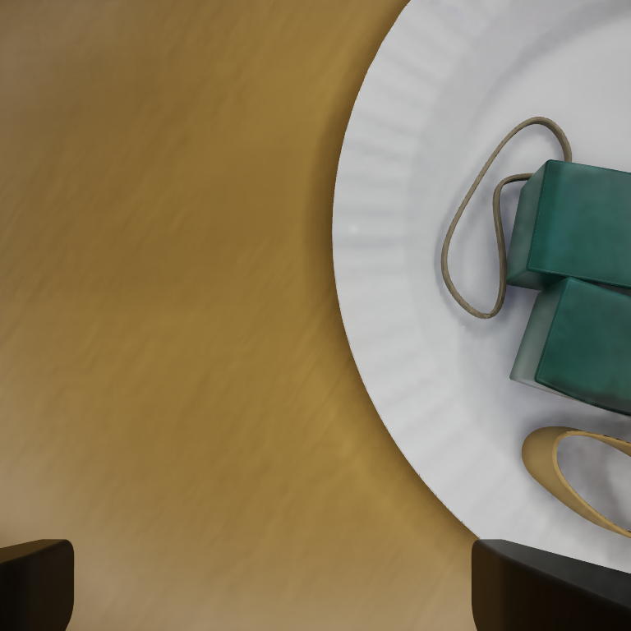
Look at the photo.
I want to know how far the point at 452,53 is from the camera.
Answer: 0.182 m
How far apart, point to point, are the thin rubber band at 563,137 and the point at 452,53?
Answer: 0.042 m
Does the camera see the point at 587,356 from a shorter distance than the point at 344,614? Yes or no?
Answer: yes
